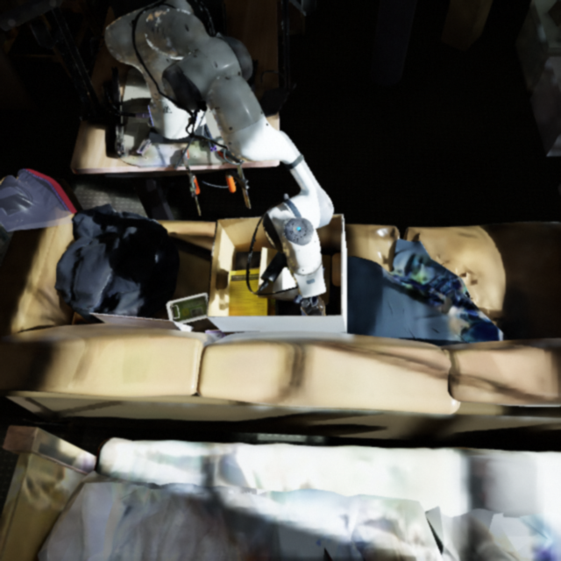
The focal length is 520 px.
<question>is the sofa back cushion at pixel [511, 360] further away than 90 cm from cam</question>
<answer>yes</answer>
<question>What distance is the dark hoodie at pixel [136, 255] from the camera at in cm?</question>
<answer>165 cm</answer>
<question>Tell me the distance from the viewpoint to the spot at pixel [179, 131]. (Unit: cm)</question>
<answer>163 cm</answer>
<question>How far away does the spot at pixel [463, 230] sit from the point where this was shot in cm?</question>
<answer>180 cm</answer>
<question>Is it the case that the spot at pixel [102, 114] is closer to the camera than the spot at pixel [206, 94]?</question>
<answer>no</answer>
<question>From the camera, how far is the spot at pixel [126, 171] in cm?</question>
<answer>168 cm</answer>
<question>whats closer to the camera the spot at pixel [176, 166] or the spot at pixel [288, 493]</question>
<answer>the spot at pixel [288, 493]</answer>
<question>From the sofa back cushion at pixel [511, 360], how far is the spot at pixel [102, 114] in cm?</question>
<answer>150 cm</answer>
